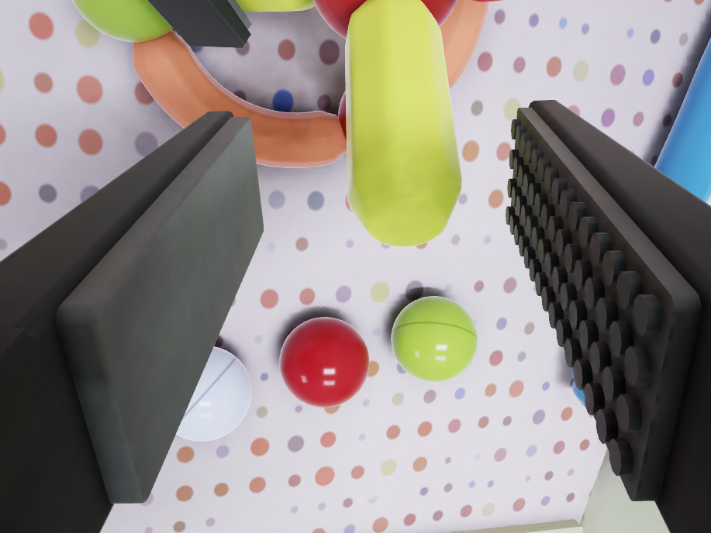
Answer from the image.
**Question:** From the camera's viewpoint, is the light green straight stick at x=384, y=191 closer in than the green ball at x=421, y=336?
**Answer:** Yes.

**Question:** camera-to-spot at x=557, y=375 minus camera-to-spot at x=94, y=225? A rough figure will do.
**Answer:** Roughly 25 cm.

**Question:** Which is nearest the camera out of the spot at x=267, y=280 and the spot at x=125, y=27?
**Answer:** The spot at x=125, y=27.

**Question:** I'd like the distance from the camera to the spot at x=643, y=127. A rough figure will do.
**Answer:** Roughly 28 cm.

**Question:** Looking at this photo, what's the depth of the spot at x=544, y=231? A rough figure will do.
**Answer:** Roughly 9 cm.

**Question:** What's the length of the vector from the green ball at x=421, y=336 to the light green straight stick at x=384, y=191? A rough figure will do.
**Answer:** Roughly 15 cm.

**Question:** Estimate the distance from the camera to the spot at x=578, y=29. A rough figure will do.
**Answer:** Roughly 25 cm.

